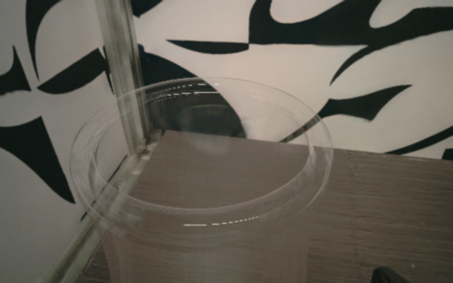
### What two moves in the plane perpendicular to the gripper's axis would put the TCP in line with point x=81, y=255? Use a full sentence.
The alignment correction needed for point x=81, y=255 in the gripper frame is 12 centimetres to the left and 15 centimetres down.

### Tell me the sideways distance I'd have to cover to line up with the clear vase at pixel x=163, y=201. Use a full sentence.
The off-center distance of the clear vase at pixel x=163, y=201 from the gripper centerline is 2 centimetres to the left.

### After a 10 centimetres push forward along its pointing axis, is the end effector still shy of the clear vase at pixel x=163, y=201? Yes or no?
No

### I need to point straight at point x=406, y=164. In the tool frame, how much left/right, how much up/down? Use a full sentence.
The sideways and vertical offset from the gripper's axis to point x=406, y=164 is 23 centimetres to the right and 12 centimetres down.

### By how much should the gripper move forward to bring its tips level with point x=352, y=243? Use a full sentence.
The fingertips would draw even with point x=352, y=243 after a forward move of 14 centimetres.

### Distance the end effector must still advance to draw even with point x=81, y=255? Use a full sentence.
The approach-axis offset between the TCP and point x=81, y=255 is 15 centimetres.

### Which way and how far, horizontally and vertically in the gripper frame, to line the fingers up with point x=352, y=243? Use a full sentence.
The sideways and vertical offset from the gripper's axis to point x=352, y=243 is 12 centimetres to the right and 13 centimetres down.

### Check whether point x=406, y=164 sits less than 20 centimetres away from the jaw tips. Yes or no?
No

